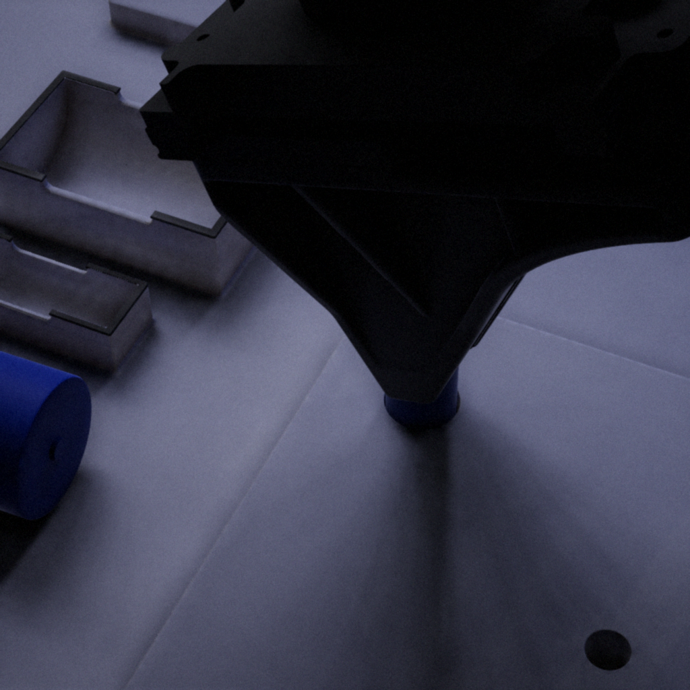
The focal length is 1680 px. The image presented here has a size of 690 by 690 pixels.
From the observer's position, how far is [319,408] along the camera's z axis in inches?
14.71

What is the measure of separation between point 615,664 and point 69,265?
6.40 inches

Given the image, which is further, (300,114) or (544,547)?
(544,547)

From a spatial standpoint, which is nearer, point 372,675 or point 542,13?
point 542,13

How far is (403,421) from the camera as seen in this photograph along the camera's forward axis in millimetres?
369

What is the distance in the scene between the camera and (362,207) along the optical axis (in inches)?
12.13

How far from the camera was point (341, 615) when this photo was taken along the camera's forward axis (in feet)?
1.11

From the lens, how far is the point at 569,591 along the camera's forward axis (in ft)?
1.12

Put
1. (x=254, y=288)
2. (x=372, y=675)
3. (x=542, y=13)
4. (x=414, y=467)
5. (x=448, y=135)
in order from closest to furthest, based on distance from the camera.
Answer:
(x=542, y=13)
(x=448, y=135)
(x=372, y=675)
(x=414, y=467)
(x=254, y=288)

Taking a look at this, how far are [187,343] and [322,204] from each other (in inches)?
4.47

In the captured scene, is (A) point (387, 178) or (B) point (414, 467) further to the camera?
(B) point (414, 467)

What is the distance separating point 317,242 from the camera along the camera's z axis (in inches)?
13.06

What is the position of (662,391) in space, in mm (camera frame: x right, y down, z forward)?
(71, 10, 376)

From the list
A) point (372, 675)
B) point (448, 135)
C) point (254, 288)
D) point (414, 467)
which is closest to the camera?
point (448, 135)

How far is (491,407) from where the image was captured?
1.225 feet

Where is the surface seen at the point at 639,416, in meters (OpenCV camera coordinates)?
(0.065, 0.016, 0.371)

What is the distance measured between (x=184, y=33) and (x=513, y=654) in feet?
0.73

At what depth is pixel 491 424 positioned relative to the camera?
1.214 feet

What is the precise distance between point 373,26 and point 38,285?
0.575 ft

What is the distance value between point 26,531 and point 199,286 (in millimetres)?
80

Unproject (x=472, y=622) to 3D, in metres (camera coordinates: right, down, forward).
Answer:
(0.025, 0.055, 0.336)

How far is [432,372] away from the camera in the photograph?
343 millimetres

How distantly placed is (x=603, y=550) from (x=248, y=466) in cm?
8.3
